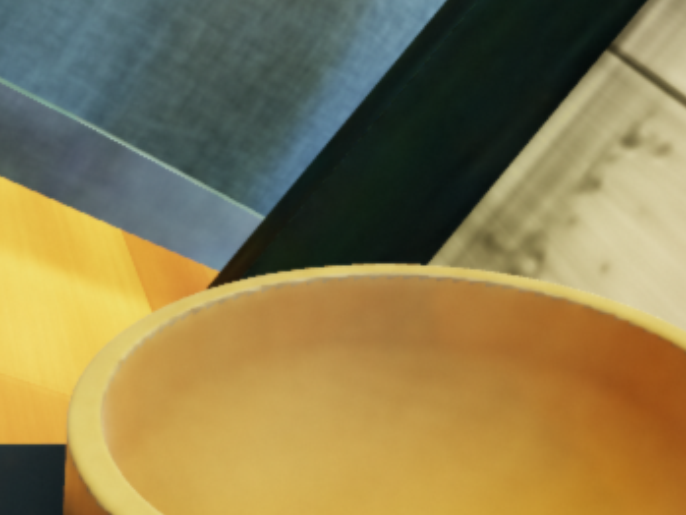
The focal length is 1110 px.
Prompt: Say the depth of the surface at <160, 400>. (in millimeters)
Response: approximately 81 millimeters

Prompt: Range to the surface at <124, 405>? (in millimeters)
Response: approximately 76 millimeters

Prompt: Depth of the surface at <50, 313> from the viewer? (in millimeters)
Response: approximately 249 millimeters

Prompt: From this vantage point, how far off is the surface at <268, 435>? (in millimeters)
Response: approximately 89 millimeters

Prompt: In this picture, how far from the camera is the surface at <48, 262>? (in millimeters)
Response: approximately 268 millimeters

